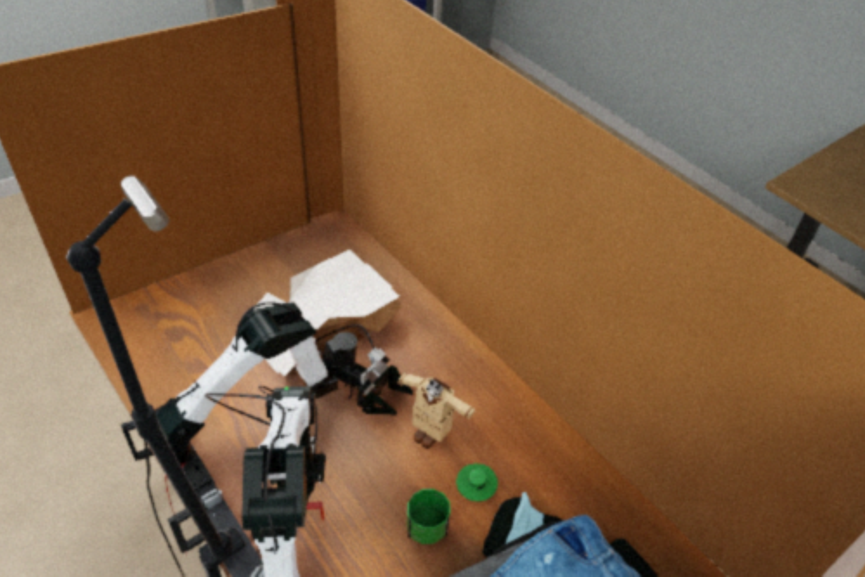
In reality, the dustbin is 0.09 m wide.
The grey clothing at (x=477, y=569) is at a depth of 1.48 m.
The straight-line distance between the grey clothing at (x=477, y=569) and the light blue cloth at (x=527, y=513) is 0.17 m.
